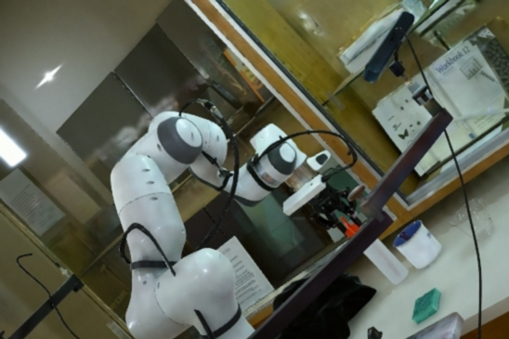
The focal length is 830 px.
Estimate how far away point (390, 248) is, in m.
2.464
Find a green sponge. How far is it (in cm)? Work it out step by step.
Pixel: (428, 305)
Opposite edges: (412, 315), (440, 296)
Apparent size = √((440 − 412)² + (315 − 296)²) = 34 px
True size ≈ 7.7 cm
Depth = focal length × true size / apparent size = 830 × 7.7 / 34 = 188.0 cm
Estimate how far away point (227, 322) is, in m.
1.500
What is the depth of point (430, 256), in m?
2.112
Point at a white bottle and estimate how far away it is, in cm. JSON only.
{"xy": [386, 267], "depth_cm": 216.2}
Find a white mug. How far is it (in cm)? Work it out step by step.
Pixel: (411, 249)
Opposite edges: (406, 257), (430, 233)
Apparent size = √((430 − 406)² + (257 − 233)²) = 34 px
True size ≈ 8.8 cm
Depth = focal length × true size / apparent size = 830 × 8.8 / 34 = 214.8 cm
